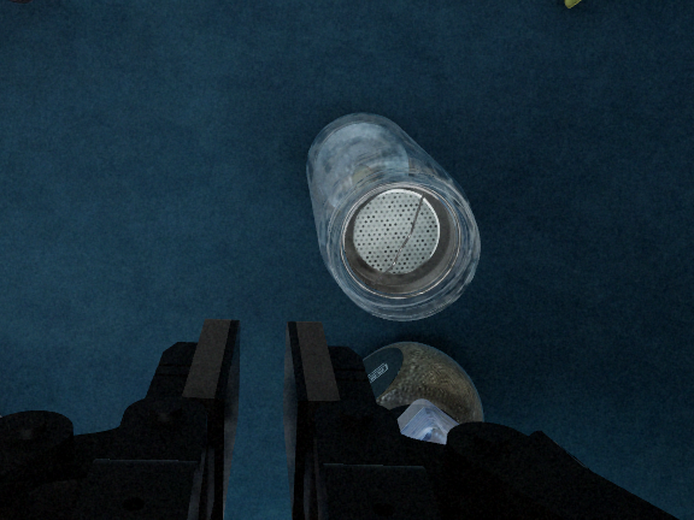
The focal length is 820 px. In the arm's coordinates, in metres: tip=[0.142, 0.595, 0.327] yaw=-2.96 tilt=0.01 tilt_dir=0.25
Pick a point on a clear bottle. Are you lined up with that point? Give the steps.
Clear bottle: at (345, 179)
Going straight down, the gripper lands at: (272, 127)
Error right in the image ≈ 0.032 m
Error up in the image ≈ 0.001 m
Image right, in the arm's axes = (cos(yaw), sin(yaw)) = (cos(-2.96), sin(-2.96)) = (-0.984, -0.181)
Image up, in the arm's axes = (-sin(yaw), cos(yaw)) = (0.181, -0.984)
Move = error right × image right + error up × image up = 0.032 × (-0.984, -0.181) + 0.001 × (0.181, -0.984) = (-0.031, -0.007) m
Goal = tip + move = (0.142, 0.595) + (-0.031, -0.007) = (0.111, 0.588) m
Length of the move = √((-0.031)² + (-0.007)²) = 0.032 m
Lined up (within 0.02 m)? 0.032 ≥ 0.02, so no
